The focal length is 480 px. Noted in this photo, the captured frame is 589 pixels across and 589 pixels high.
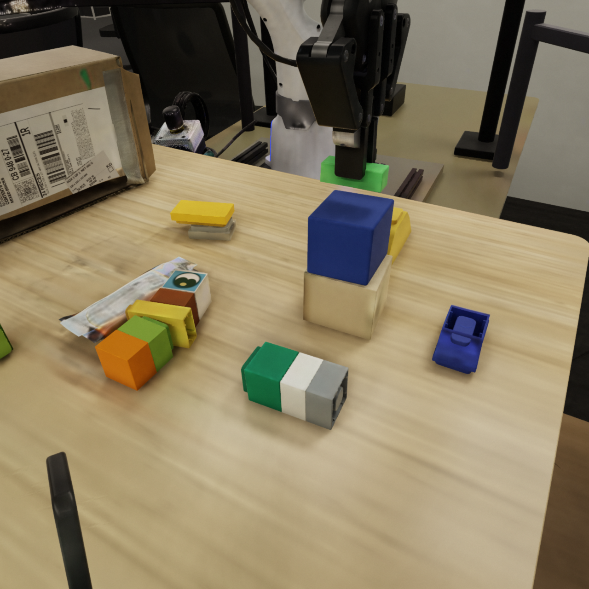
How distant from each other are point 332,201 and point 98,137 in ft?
1.158

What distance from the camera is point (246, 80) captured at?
3.754ft

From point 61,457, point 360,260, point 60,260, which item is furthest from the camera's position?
point 60,260

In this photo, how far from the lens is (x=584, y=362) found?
165.3 cm

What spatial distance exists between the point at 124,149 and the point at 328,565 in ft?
1.760

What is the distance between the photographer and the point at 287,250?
51.8 cm

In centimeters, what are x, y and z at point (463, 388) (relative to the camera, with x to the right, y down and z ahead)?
(12.6, 7.0, 36.0)

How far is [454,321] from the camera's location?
40.1 cm

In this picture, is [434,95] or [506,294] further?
[434,95]

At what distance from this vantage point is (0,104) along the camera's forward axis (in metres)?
0.485

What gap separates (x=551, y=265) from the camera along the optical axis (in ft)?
1.587

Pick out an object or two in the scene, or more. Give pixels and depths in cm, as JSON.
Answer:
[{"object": "yellow toy brick", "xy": [204, 211], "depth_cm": 53.1}, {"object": "wooden block", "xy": [359, 312], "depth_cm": 39.1}, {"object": "blue toy block", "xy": [333, 236], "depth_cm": 36.2}]

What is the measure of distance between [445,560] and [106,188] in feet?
1.870

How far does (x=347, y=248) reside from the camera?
36.3 centimetres

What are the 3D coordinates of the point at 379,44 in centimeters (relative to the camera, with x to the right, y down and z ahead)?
(5.1, -15.1, 29.1)

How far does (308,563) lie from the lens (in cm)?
26.5

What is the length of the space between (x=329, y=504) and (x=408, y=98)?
4.373 feet
